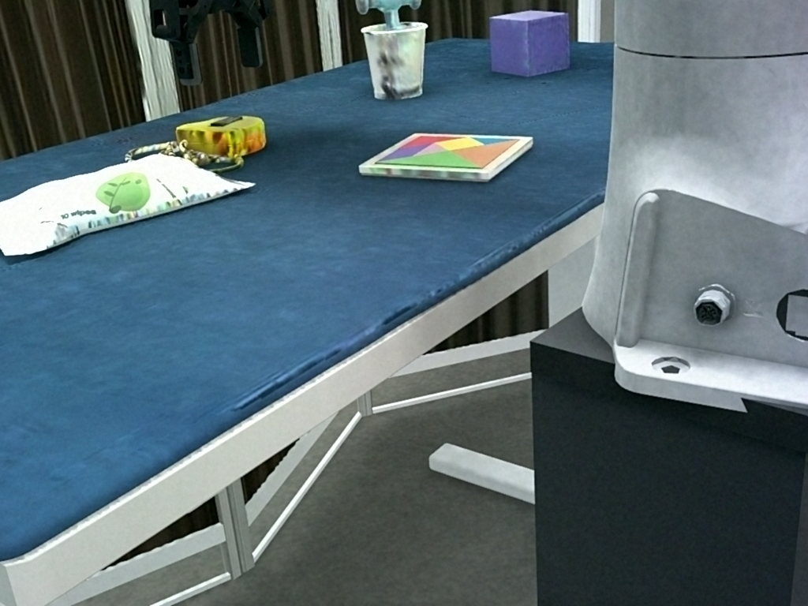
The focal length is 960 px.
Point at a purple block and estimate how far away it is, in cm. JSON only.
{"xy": [523, 51], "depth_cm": 119.6}
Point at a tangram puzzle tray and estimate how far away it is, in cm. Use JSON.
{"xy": [369, 166], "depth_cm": 82.8}
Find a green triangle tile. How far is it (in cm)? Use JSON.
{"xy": [446, 161], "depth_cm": 82.2}
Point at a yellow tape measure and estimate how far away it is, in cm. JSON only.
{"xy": [246, 132], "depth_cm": 92.5}
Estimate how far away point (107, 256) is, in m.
0.69
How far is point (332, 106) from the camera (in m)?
1.12
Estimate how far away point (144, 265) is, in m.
0.66
